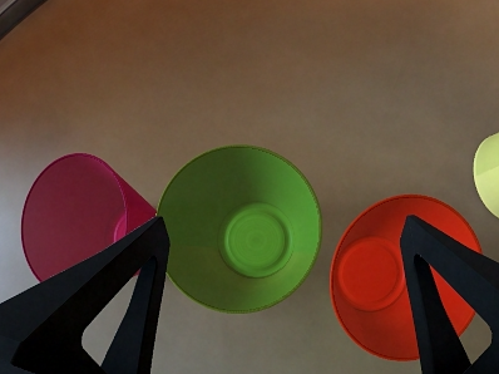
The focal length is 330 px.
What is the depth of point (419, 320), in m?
0.098
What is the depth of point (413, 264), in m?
0.105
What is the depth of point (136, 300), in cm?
9.8
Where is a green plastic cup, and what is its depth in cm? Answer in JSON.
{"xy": [242, 256], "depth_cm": 22.3}
